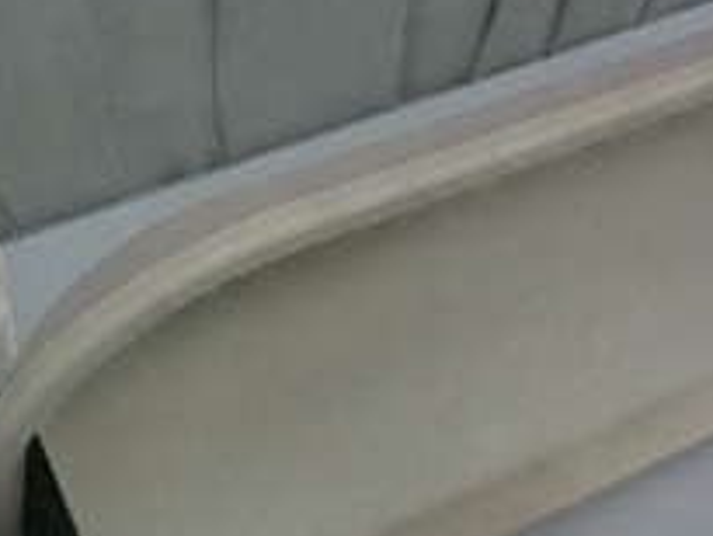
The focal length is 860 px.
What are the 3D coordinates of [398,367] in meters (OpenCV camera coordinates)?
(0.005, 0.018, 0.174)

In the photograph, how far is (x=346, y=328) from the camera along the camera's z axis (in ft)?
0.48

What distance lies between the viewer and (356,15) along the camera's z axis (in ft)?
1.43

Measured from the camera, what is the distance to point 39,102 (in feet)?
1.14

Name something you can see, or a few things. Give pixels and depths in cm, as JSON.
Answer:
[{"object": "beige plate", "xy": [582, 328], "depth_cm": 22.0}]

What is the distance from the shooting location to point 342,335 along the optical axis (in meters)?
0.15

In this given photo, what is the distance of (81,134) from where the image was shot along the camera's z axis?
37.1 centimetres

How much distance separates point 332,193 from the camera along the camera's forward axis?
0.287 ft

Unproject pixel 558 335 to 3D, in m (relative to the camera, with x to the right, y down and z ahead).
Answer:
(0.039, 0.014, 0.214)

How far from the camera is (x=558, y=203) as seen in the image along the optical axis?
0.504ft

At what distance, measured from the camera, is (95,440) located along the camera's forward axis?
0.13 meters
